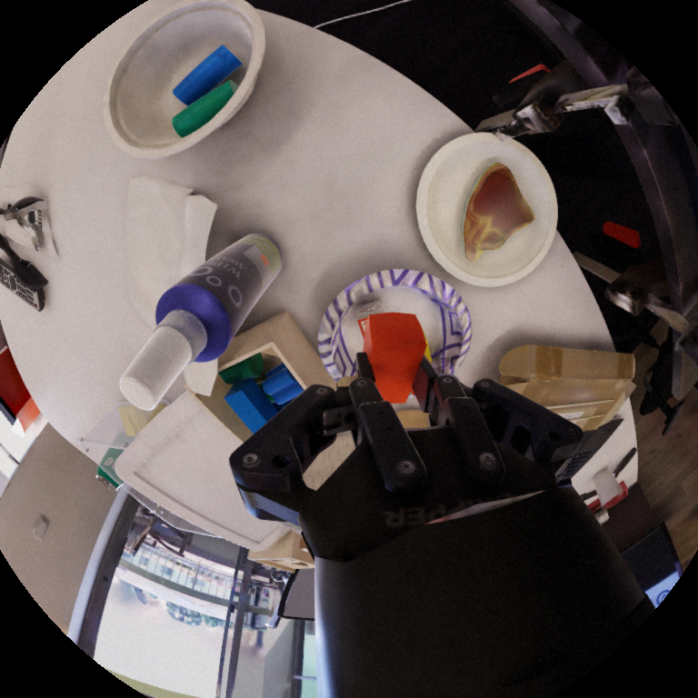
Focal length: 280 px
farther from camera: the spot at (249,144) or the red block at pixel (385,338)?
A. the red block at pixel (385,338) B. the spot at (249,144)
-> B. the spot at (249,144)
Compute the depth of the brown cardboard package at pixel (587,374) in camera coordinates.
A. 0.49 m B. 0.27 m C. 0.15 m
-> B. 0.27 m
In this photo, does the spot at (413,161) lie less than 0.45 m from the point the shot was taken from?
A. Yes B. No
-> A. Yes
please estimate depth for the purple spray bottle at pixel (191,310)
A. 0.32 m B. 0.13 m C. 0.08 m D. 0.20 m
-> B. 0.13 m
